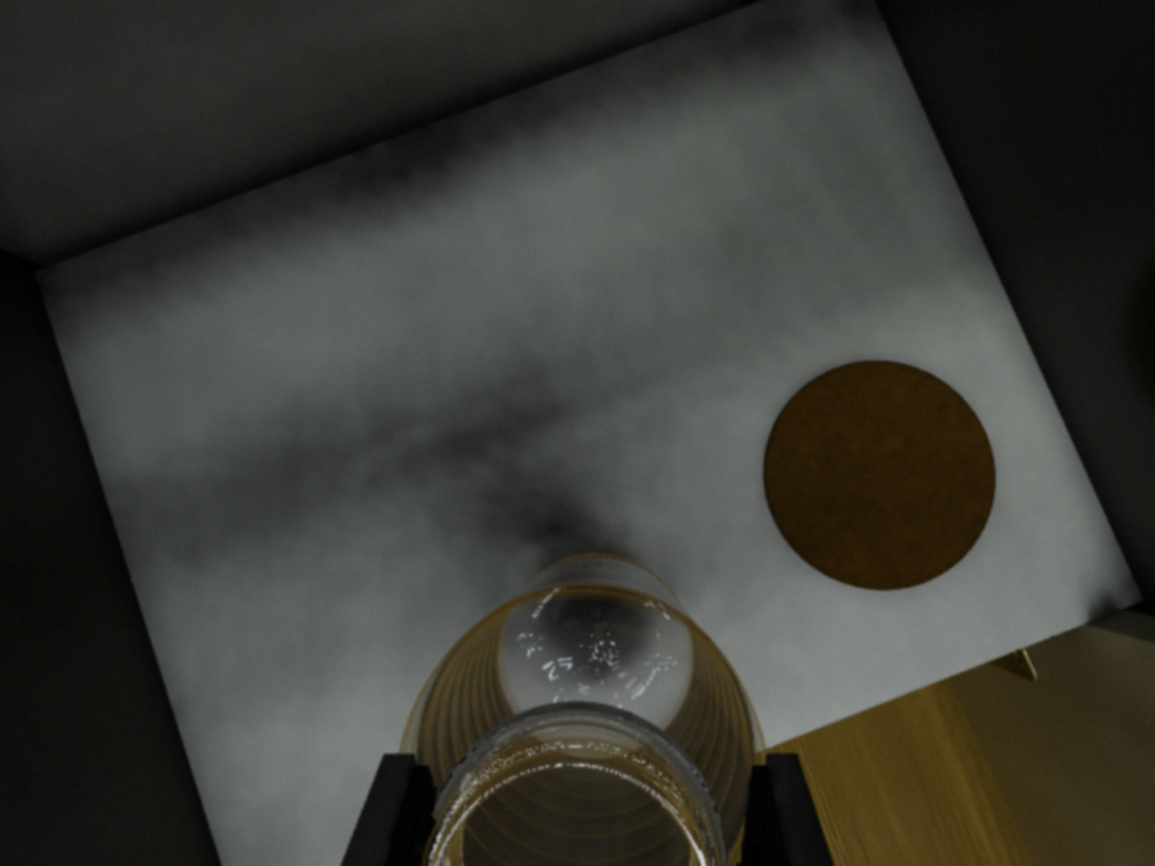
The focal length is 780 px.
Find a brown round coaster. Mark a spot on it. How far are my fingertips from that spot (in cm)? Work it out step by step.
Where the fingertips would meet: pixel (591, 819), depth ≈ 10.7 cm
Brown round coaster: pixel (916, 507), depth ≈ 30.4 cm
Forward = object depth − fingertip depth = 30.4 − 10.7 = 19.7 cm
Right of the fingertips ≈ 12.1 cm
Down from the fingertips ≈ -2.4 cm
Total distance = √(forward² + right² + down²) = √(19.7² + 12.1² + (-2.4)²) = 23.2 cm
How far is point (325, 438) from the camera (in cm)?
31.4
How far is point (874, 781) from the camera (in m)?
0.615
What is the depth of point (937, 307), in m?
0.315
